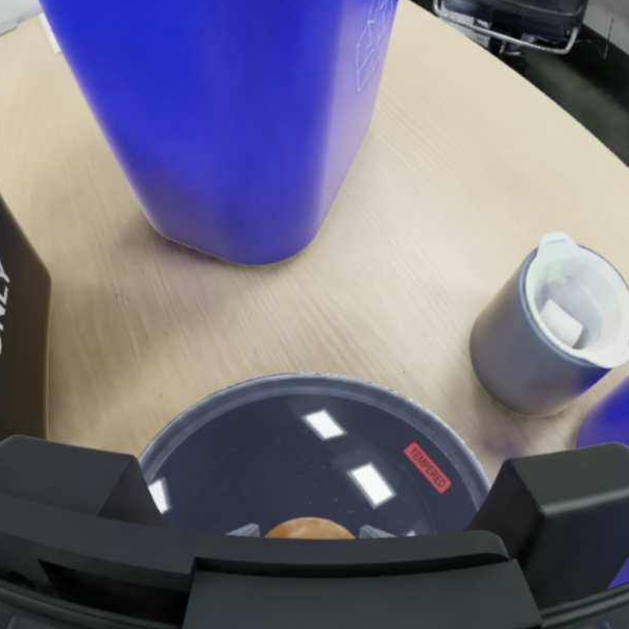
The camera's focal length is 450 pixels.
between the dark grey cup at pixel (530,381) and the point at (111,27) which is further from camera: the dark grey cup at pixel (530,381)
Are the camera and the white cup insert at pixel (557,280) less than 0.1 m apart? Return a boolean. false
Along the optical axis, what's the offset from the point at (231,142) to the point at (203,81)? -0.034 m
